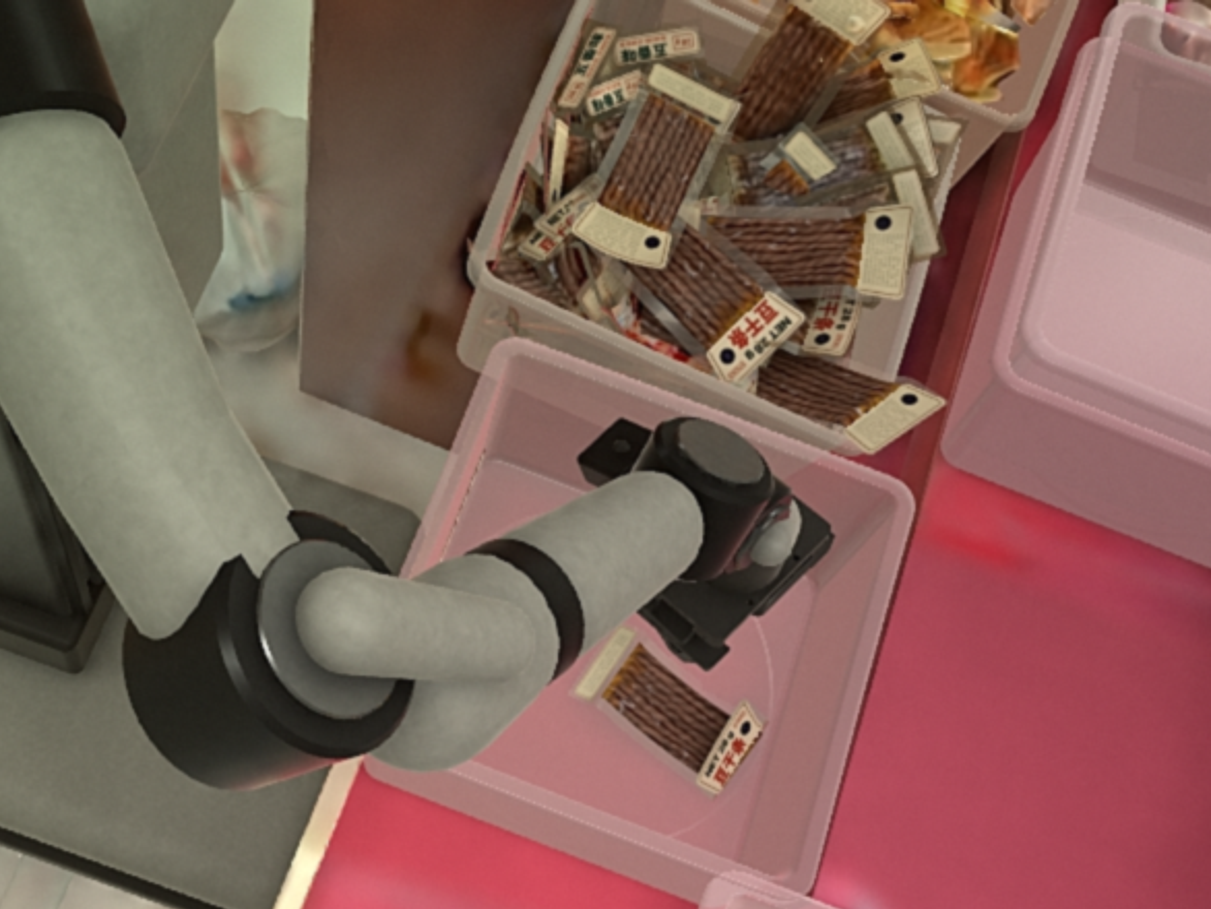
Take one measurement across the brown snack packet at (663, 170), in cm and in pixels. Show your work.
Real span ≈ 7.2 cm
Endpoints: (609, 145), (702, 189)
Apparent span = √((702 - 609)² + (189 - 145)²) = 103 px
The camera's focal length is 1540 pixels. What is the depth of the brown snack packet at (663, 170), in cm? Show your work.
Depth = focal length × real span / apparent span = 1540 × 7.2 / 103 = 107.7 cm
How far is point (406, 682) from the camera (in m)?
0.545
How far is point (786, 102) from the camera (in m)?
1.104
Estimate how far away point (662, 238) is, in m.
1.047
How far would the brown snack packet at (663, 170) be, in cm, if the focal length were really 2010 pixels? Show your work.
Depth = focal length × real span / apparent span = 2010 × 7.2 / 103 = 140.5 cm
